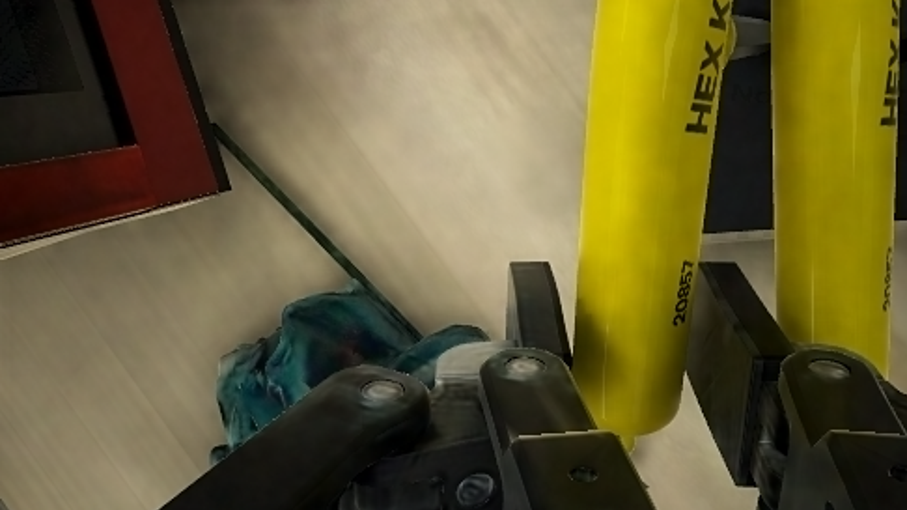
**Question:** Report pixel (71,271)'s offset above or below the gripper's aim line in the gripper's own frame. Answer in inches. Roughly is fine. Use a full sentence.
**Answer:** The gripper's vertical error to pixel (71,271), expressed in its own frame, is 4 in down.

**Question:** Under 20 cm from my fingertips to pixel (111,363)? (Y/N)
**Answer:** N.

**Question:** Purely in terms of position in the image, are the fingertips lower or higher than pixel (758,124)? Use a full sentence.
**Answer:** In the image, the fingertips appear lower than pixel (758,124).

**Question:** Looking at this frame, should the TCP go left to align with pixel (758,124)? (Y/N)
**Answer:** N.

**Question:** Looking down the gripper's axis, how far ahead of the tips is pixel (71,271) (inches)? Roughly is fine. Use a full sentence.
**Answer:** To be level with pixel (71,271), the gripper must still advance 11 in.

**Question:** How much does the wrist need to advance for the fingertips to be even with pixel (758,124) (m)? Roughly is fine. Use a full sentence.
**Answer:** Depth-wise, along the approach, pixel (758,124) lies in front of the fingers by 0.13 m.

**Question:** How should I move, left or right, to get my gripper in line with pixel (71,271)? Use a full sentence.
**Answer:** To line up with pixel (71,271), the gripper must shift left.

